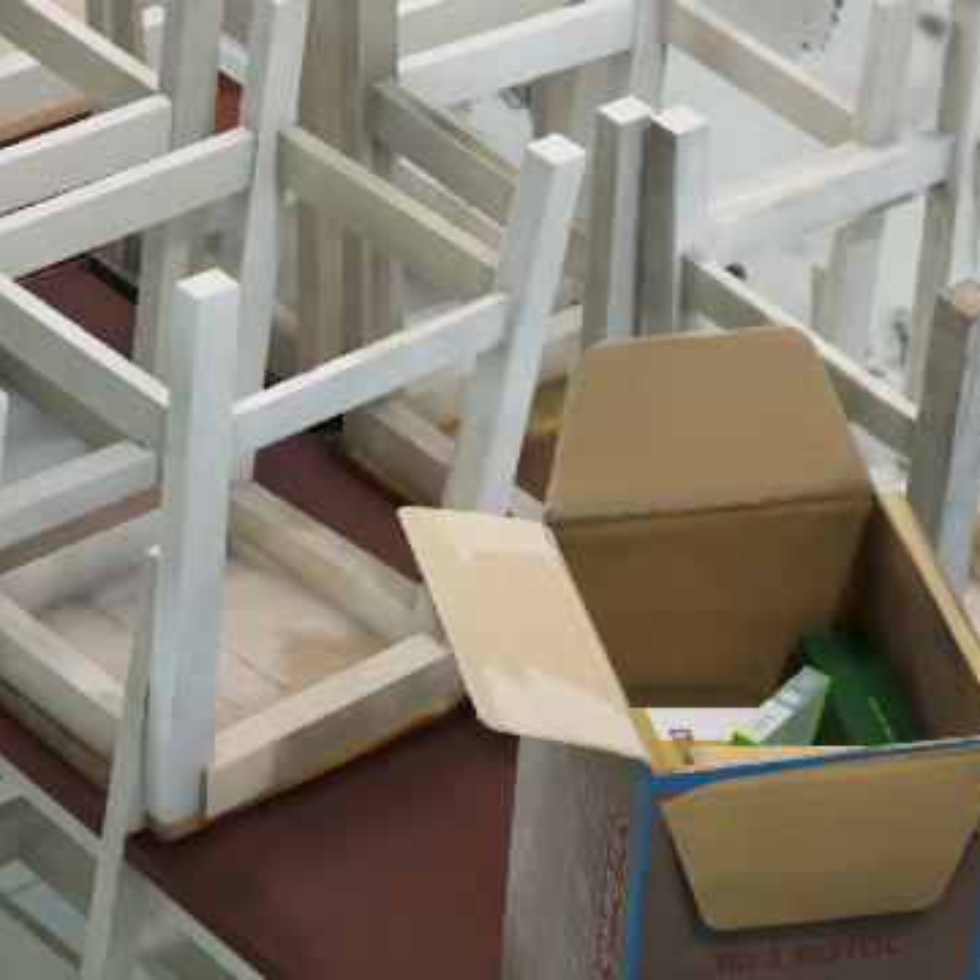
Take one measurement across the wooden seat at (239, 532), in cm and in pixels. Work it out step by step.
True span: about 62.7 cm
Edge pixels: (233, 813), (251, 22)
Apparent span = sqrt((251 - 233)^2 + (813 - 22)^2) = 791 px
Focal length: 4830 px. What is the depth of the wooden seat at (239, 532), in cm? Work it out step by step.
Depth = focal length * true span / apparent span = 4830 * 62.7 / 791 = 382.9 cm
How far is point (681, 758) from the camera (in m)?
3.363
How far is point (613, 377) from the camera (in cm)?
337.8
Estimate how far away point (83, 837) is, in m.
3.873
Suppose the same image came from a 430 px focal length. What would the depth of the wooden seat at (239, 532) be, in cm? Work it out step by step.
Depth = focal length * true span / apparent span = 430 * 62.7 / 791 = 34.1 cm
